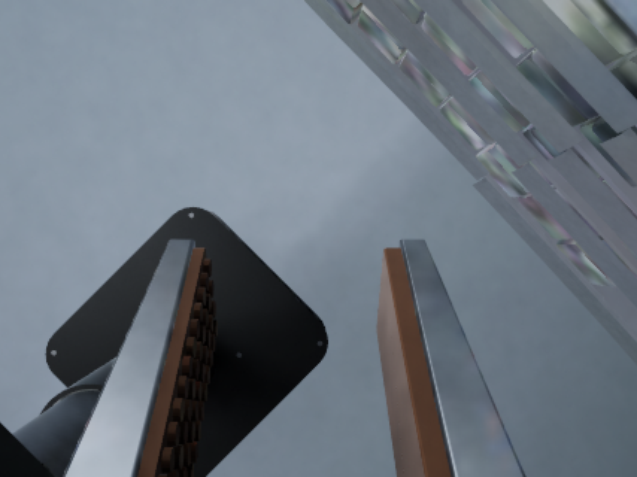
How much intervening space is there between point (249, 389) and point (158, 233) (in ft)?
1.382

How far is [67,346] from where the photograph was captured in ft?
4.802

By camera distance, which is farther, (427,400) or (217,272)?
(217,272)

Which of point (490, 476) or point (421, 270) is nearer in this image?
point (490, 476)

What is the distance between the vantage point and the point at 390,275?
0.106 m

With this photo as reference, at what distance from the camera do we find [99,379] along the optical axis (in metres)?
0.907

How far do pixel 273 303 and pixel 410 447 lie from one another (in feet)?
4.604

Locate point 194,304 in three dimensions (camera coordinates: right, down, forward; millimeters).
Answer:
(-20, 11, 101)

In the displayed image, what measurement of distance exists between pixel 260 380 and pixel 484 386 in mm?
1434

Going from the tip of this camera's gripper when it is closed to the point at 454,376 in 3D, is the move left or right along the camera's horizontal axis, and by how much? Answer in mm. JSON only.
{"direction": "right", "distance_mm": 22}

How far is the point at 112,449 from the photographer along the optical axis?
0.076 m

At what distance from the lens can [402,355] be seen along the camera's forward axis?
0.302ft

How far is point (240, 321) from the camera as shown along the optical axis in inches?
58.08

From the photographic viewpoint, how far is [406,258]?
10.9 centimetres

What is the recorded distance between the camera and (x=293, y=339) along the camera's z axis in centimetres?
147.8

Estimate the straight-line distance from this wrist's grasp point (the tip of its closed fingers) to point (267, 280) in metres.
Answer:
1.367

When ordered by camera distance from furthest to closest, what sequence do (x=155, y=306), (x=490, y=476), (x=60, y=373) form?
(x=60, y=373)
(x=155, y=306)
(x=490, y=476)

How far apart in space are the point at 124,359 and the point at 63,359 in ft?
4.957

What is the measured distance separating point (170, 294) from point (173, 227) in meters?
1.407

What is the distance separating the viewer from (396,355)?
0.321ft

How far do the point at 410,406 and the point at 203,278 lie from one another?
42 millimetres

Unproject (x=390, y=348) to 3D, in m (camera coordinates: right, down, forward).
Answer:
(0.012, 0.018, 0.104)

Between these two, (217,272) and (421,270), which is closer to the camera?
(421,270)

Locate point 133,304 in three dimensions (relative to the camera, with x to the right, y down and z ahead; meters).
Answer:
(-0.430, 0.155, 1.468)

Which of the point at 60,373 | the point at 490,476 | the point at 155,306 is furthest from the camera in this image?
the point at 60,373

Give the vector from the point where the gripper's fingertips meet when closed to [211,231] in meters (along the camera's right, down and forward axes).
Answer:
(-0.246, -0.025, 1.356)

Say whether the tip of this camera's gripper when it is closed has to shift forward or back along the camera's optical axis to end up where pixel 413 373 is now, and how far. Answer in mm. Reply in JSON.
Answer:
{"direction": "back", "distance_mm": 30}
